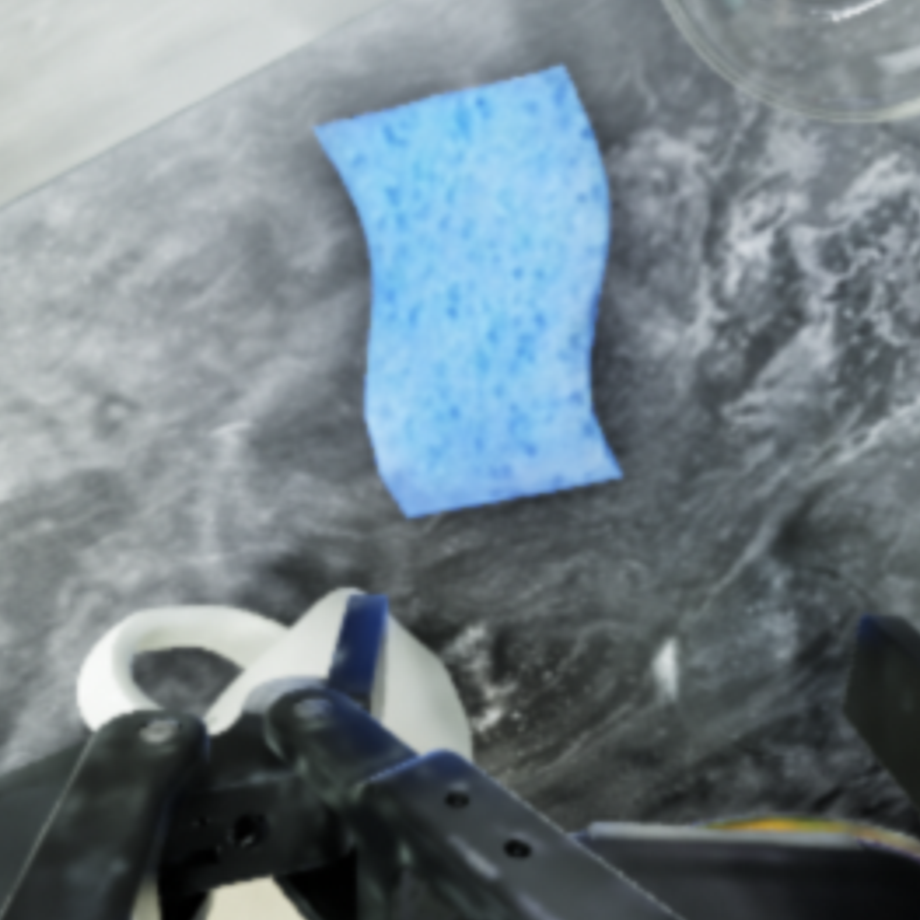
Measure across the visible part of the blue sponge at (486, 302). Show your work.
Physical span ≈ 11.6 cm
Endpoints: (448, 94), (522, 496)
Apparent span = √((522 - 448)² + (496 - 94)²) = 409 px
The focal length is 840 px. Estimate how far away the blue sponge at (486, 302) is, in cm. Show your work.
Distance = focal length · physical span / apparent span = 840 · 11.6 / 409 = 23.8 cm
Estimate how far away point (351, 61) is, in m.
0.245
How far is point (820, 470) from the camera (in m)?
0.281
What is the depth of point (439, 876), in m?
0.082
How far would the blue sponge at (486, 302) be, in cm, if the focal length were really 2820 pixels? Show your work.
Distance = focal length · physical span / apparent span = 2820 · 11.6 / 409 = 80.0 cm
